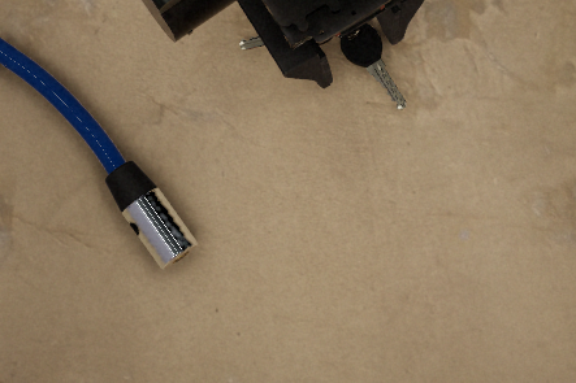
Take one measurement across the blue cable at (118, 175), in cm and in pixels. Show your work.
Real span ≈ 15.0 cm
Edges: (21, 52), (183, 257)
Span in pixels = sqrt((183 - 21)^2 + (257 - 52)^2) = 261 px
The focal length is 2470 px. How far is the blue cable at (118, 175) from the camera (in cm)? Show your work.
Distance = focal length * real span / span in pixels = 2470 * 15.0 / 261 = 142.0 cm
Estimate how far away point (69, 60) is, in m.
1.40
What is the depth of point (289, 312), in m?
1.38
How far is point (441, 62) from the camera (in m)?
1.40
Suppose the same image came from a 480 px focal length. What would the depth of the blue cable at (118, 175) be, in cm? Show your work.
Distance = focal length * real span / span in pixels = 480 * 15.0 / 261 = 27.6 cm
